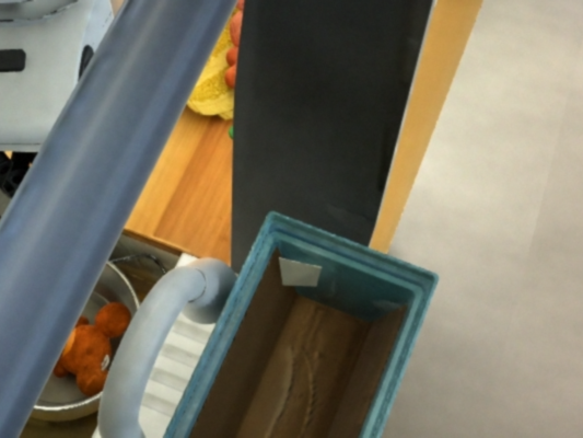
**Question:** In this picture, how far from the camera is the tap spout near 185,286?
**Answer:** 0.484 meters

**Question:** In this picture, how far from the camera is the surface at 174,98?
**Answer:** 0.187 meters

**Question:** In this picture, how far from the camera is the surface at 373,84?
**Answer:** 0.453 meters

**Question:** In this picture, how far from the camera is the surface at 47,221?
**Answer:** 0.169 meters

